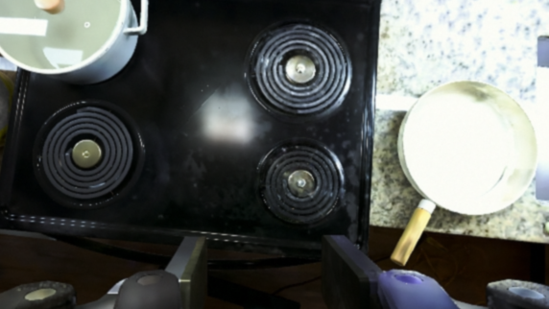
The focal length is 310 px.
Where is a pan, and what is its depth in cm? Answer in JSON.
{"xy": [481, 146], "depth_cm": 70.7}
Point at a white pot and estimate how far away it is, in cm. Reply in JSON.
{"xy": [110, 65], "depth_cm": 59.2}
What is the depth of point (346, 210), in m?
0.637
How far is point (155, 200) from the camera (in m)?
0.636
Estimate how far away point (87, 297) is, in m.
1.484
